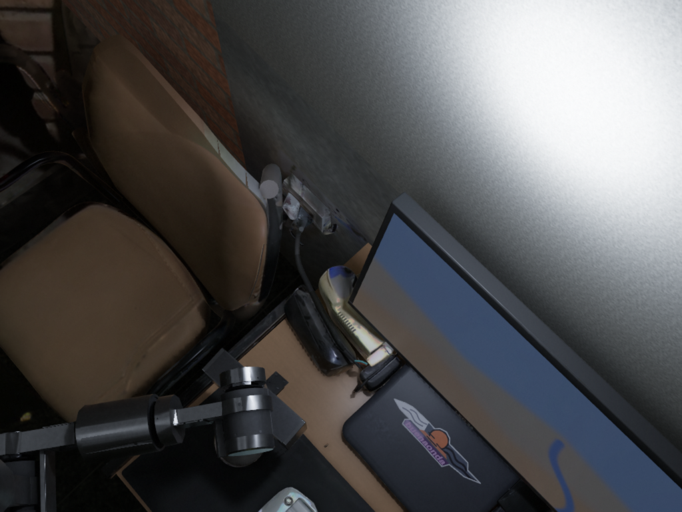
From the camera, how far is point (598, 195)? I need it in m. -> 0.74
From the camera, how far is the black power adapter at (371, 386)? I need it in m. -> 1.29
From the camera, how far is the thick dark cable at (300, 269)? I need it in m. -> 1.33
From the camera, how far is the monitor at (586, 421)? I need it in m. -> 0.95
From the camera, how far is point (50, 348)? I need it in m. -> 1.59
